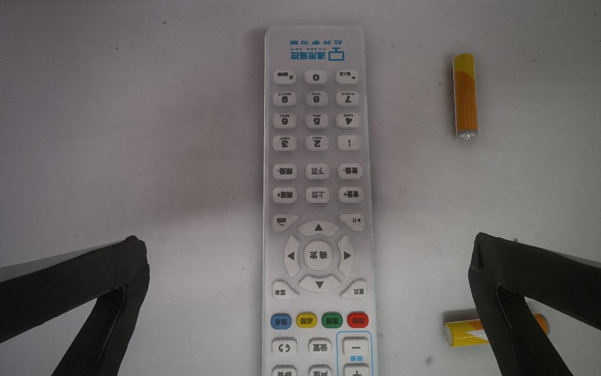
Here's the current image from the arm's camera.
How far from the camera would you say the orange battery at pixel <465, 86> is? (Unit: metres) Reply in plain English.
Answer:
Approximately 0.186 m.
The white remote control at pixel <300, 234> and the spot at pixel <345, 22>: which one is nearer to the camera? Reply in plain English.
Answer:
The white remote control at pixel <300, 234>, by the look of it.
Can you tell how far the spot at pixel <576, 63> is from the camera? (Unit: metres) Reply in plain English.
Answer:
Close to 0.201 m.
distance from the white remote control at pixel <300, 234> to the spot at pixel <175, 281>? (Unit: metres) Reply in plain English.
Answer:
approx 0.064 m
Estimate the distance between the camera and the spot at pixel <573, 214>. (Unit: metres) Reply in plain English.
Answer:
0.183 m, roughly.
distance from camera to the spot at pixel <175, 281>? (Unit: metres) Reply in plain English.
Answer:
0.174 m.
